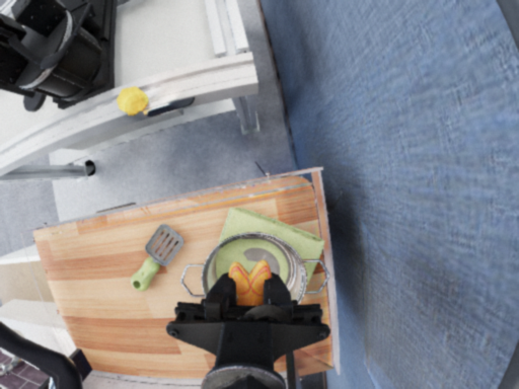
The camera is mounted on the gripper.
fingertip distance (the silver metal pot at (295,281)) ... 7 cm
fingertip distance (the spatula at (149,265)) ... 12 cm
